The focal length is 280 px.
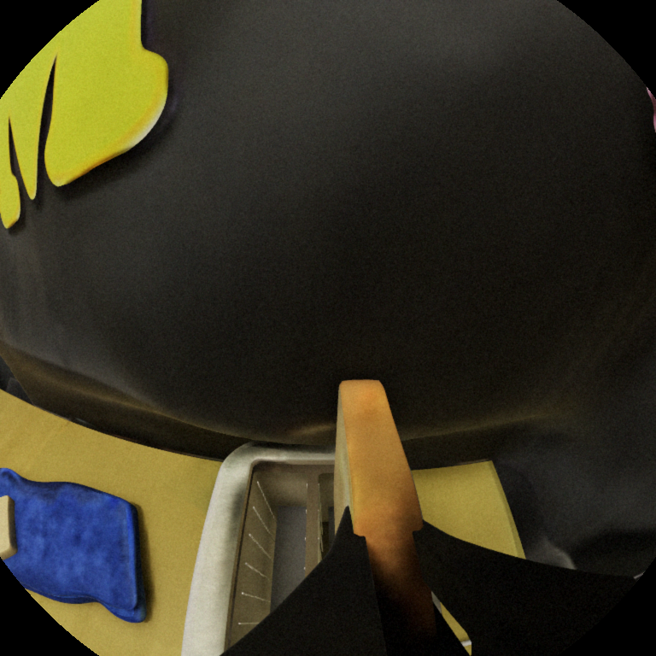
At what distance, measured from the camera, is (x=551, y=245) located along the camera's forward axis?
77 millimetres

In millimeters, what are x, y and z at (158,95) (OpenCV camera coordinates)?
(-79, -109, 78)

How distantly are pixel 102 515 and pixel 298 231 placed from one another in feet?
1.237

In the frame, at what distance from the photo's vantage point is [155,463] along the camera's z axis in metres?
0.301

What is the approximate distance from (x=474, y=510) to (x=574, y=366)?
220 mm

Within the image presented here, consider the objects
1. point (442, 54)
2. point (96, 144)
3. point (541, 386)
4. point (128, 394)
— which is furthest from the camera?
point (128, 394)

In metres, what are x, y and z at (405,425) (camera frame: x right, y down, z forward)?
(0.043, 0.054, 0.141)

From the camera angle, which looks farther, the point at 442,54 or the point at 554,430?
the point at 554,430

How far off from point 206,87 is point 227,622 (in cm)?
24.6

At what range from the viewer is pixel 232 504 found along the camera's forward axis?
0.131 meters

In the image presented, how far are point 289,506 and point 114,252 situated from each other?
236mm

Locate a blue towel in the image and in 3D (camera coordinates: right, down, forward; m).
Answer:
(108, 546), at (-0.242, 0.240, 0.163)

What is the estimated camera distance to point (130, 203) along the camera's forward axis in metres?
0.117

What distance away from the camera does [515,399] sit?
0.474 feet

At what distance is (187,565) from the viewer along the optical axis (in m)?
0.191

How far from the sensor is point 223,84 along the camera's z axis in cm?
7.8

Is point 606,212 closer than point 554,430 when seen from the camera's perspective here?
Yes

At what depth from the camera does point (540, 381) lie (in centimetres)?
13.8
